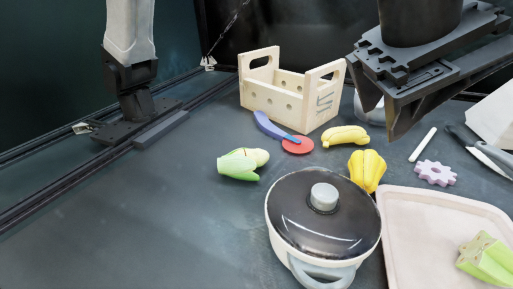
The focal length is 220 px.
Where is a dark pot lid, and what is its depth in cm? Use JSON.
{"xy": [309, 223], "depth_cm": 20.8}
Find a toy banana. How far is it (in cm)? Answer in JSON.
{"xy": [337, 134], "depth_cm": 40.3}
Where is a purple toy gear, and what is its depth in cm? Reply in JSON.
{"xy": [429, 170], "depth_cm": 34.6}
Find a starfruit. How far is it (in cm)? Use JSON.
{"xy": [484, 251], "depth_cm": 21.2}
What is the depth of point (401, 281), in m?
0.223
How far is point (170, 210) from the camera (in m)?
0.306
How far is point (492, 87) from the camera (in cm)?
55.2
